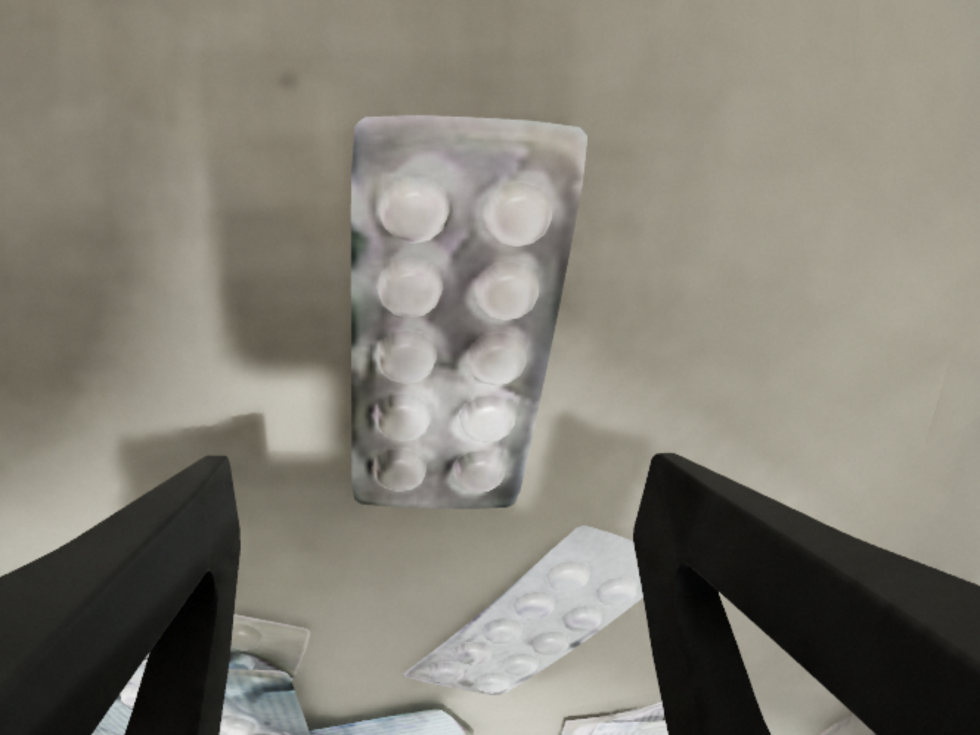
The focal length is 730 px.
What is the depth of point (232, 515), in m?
0.087
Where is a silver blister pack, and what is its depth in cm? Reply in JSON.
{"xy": [459, 428], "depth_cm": 13.2}
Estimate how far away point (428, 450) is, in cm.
13.5
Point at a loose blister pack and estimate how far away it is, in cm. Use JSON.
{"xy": [573, 594], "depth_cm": 16.9}
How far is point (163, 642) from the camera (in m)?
0.074
